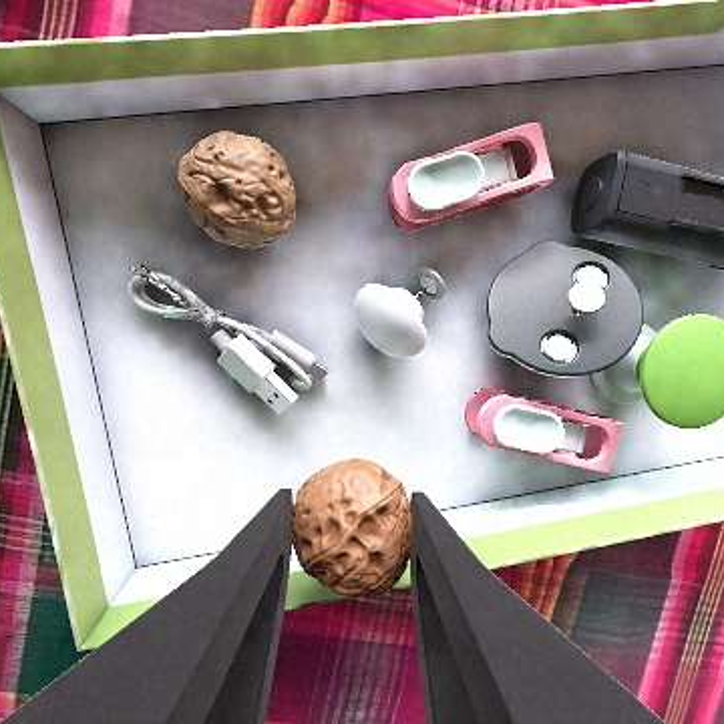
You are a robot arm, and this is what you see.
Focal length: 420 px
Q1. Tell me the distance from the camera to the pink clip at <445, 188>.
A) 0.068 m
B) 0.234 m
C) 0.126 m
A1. C

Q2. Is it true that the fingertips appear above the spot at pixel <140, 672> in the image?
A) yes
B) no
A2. A

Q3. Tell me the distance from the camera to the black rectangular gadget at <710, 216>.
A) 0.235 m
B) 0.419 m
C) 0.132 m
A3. C

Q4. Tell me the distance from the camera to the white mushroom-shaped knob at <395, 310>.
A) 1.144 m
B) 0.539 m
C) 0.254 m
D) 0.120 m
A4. D

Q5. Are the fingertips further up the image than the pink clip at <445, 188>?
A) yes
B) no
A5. B

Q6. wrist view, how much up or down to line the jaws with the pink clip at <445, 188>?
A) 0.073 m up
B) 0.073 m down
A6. A

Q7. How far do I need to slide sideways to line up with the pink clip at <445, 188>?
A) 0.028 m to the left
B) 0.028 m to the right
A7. B

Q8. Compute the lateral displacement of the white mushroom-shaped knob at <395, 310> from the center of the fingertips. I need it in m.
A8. 0.012 m to the right

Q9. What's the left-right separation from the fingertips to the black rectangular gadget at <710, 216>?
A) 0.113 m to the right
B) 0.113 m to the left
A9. A

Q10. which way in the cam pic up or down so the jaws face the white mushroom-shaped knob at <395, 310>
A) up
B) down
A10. A

